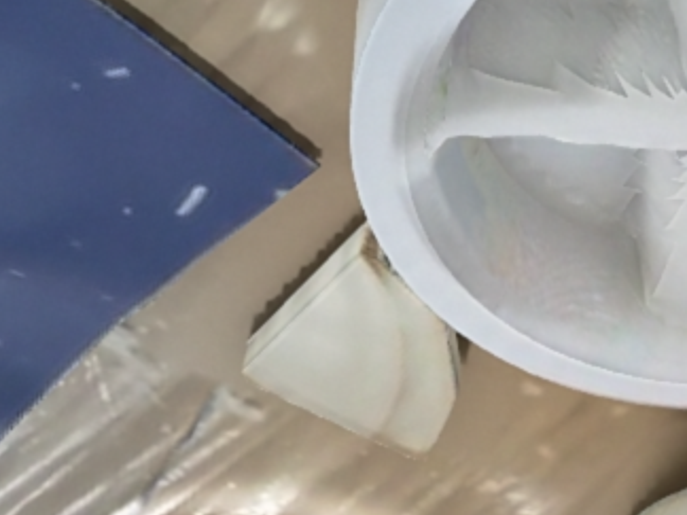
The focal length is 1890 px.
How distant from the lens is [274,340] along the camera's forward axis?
305mm

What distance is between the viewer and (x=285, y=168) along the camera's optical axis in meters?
0.286

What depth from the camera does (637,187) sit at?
9.93 inches

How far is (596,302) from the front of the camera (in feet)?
0.846

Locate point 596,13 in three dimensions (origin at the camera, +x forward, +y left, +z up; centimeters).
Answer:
(23.4, -3.1, 3.0)

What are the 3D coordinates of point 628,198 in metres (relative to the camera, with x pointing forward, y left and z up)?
(0.255, -0.038, 0.008)

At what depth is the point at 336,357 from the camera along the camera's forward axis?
0.306 m

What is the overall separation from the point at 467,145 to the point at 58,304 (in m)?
0.093

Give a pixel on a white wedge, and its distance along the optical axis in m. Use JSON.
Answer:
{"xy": [370, 369], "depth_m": 0.307}

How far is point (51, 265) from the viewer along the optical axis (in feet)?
0.995

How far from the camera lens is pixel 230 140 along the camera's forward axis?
0.284 m

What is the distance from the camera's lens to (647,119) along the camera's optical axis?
23.2 cm
